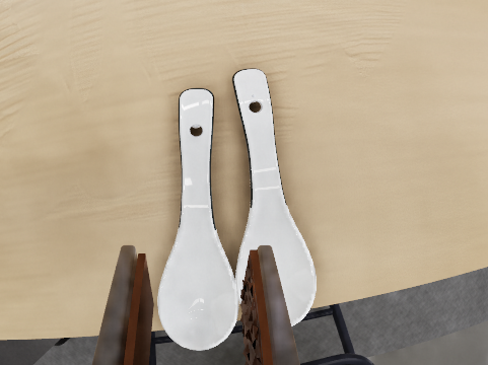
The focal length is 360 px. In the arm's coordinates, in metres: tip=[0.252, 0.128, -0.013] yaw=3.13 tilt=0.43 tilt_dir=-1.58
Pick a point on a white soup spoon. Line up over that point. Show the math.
White soup spoon: pixel (190, 322)
Spot straight below the gripper: (197, 204)
Gap right in the image ≈ -0.003 m
Gap up in the image ≈ -0.070 m
Image right, in the arm's axes = (cos(yaw), sin(yaw)) = (cos(3.13), sin(3.13)) = (-1.000, 0.012)
Image up, in the arm's axes = (-sin(yaw), cos(yaw)) = (-0.012, -1.000)
Move = gap right × image right + gap up × image up = -0.003 × (-1.000, 0.012) + (-0.070) × (-0.012, -1.000) = (0.004, 0.070) m
New position = tip + move = (0.252, 0.128) + (0.004, 0.070) = (0.256, 0.198) m
Length of the move = √(0.004² + 0.070²) = 0.070 m
Lined up before the move (within 0.02 m)? 0.070 ≥ 0.02, so no
